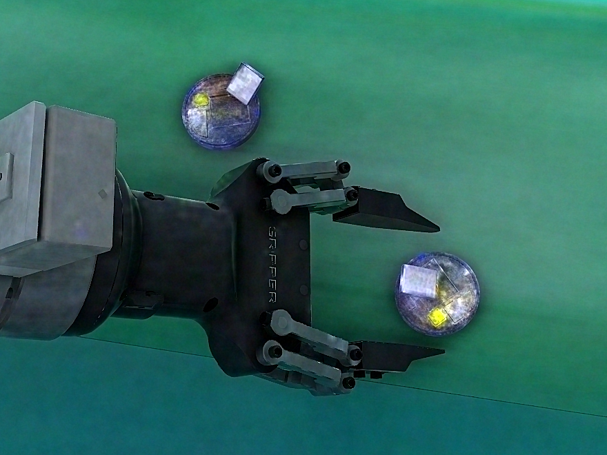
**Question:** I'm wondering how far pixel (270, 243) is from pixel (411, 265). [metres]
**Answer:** 0.106

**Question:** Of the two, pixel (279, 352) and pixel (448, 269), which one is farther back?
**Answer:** pixel (448, 269)

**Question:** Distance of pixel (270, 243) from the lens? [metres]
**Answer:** 0.422

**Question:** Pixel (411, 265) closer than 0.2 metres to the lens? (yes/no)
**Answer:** No

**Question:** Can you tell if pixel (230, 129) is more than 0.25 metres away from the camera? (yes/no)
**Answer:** Yes

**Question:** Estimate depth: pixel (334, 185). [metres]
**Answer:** 0.459

